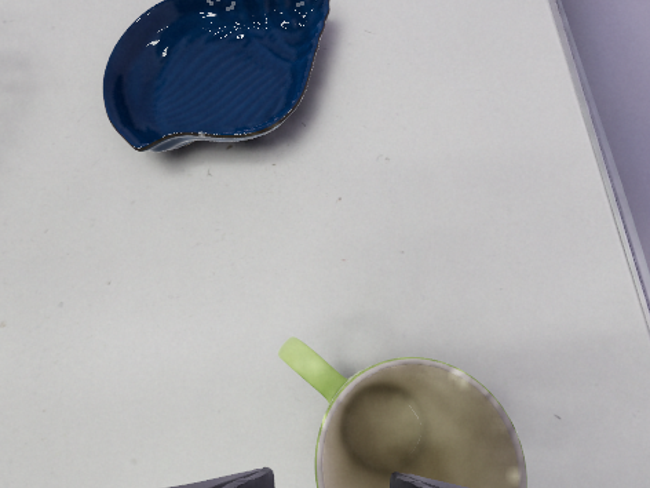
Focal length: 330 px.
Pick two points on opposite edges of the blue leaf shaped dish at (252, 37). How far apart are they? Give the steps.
Real size ≈ 17.2 cm
Opposite edges: (103, 78), (315, 57)
Size in pixels = √((315 − 103)² + (78 − 57)²) = 213 px
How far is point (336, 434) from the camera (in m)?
0.207
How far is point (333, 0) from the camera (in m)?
0.324
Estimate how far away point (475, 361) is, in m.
0.238
